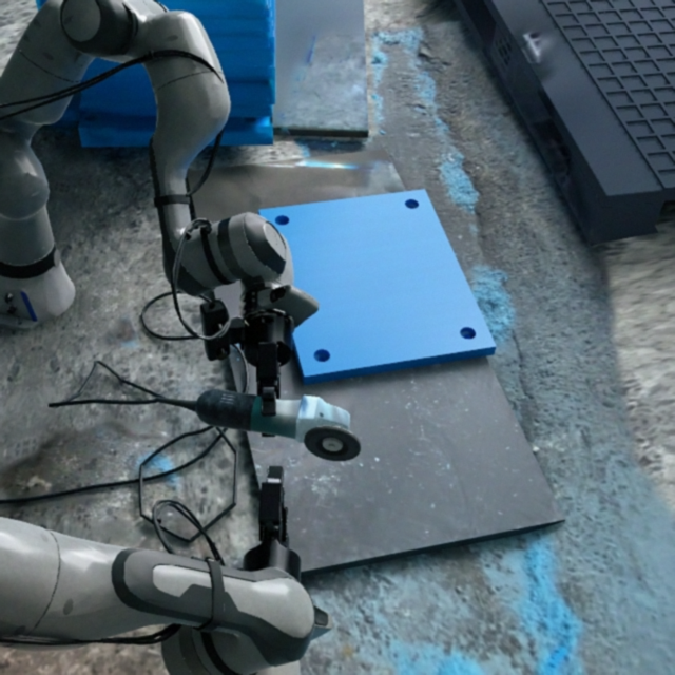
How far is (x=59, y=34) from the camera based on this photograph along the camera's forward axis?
1.46 m

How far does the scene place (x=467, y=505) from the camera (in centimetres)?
155.0

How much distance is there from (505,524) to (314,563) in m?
0.32

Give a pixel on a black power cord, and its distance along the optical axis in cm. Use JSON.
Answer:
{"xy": [140, 493], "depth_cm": 155.2}

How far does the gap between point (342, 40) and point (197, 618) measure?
1.88 m

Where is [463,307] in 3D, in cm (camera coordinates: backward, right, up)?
(-181.4, 24.3, 5.8)

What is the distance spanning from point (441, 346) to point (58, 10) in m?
0.86

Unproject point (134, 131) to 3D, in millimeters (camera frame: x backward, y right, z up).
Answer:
(-2052, -442, 449)

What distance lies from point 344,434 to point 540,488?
1.433ft

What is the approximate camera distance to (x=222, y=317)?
1.41m

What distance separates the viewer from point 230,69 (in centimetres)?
197.5

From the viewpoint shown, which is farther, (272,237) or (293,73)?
(293,73)

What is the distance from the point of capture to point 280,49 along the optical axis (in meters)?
2.42

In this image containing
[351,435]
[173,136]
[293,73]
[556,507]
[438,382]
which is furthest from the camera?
[293,73]

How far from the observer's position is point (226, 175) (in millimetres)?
2084

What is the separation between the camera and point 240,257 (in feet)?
4.65

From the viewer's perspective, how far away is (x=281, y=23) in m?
2.51

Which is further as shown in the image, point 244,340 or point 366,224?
point 366,224
